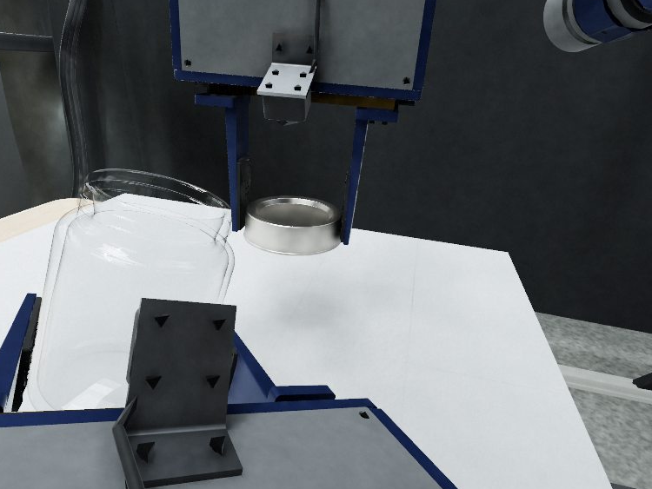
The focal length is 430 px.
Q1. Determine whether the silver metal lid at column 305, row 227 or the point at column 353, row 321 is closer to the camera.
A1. silver metal lid at column 305, row 227

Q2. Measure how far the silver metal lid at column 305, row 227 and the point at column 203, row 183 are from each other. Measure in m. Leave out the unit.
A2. 1.241

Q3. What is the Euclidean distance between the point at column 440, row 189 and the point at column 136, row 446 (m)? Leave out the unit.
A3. 1.282

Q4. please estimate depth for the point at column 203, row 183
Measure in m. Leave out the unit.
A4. 1.443

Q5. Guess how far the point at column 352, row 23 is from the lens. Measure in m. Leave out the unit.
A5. 0.243

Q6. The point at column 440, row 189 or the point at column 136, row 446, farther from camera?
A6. point at column 440, row 189

